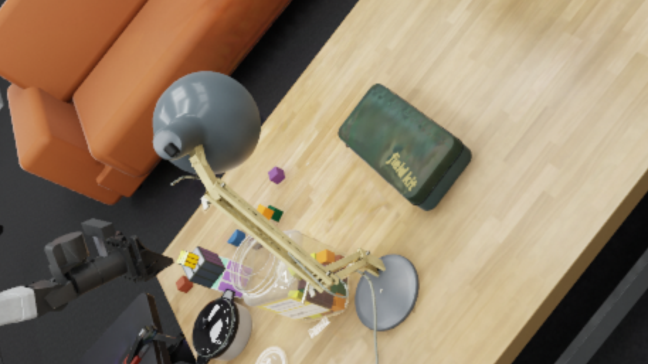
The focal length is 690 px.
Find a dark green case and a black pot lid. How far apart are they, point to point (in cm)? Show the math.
Dark green case: pixel (406, 146), depth ≈ 127.7 cm
Black pot lid: pixel (221, 313), depth ≈ 138.4 cm
Offset across the image ≈ 49.9 cm
Depth offset = 138.4 − 127.7 = 10.7 cm
Straight-line distance = √(offset across the image² + depth offset²) = √(49.9² + 10.7²) = 51.0 cm
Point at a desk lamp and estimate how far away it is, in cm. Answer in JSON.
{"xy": [223, 112], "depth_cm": 99.7}
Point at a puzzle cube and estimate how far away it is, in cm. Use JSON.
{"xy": [213, 271], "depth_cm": 142.1}
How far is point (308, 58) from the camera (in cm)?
298.5
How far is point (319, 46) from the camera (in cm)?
297.5
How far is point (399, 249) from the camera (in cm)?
127.3
